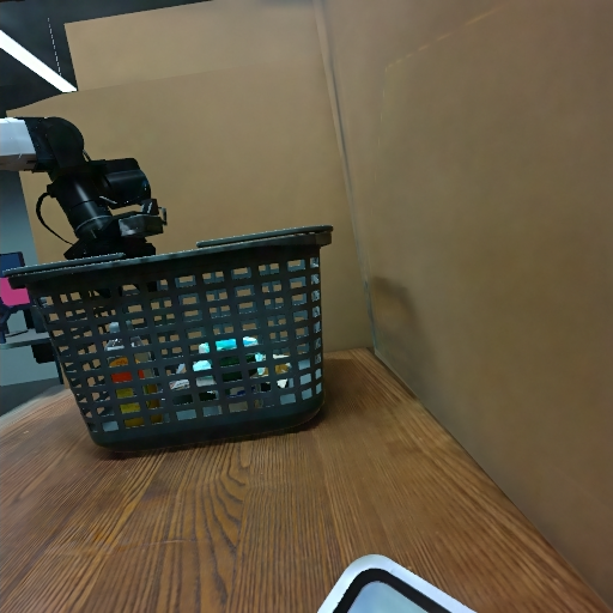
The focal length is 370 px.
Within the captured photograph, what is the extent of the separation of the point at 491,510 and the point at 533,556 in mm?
52

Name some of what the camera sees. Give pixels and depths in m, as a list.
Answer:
- grey plastic basket [284, 406]: 0.520 m

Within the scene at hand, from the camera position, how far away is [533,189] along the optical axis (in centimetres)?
23.8

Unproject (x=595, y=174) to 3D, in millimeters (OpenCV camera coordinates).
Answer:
(147, -67, 190)

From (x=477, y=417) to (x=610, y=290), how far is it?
22.7 cm

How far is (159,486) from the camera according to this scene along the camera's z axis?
1.469 ft

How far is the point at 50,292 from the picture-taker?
18.49 inches

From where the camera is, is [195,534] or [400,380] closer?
[195,534]

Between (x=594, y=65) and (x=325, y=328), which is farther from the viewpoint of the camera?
(x=325, y=328)

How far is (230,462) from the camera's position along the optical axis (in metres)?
0.479

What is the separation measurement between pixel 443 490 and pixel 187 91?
3.002 feet

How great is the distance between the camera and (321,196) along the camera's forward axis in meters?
0.878

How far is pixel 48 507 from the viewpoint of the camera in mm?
439

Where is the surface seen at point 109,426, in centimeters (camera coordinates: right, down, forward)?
(-30.6, 18.7, 58.2)

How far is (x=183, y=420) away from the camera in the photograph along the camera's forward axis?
1.692 feet

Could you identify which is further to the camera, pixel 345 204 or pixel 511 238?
pixel 345 204

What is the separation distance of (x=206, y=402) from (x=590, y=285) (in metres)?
0.446

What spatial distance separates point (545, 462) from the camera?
278 millimetres
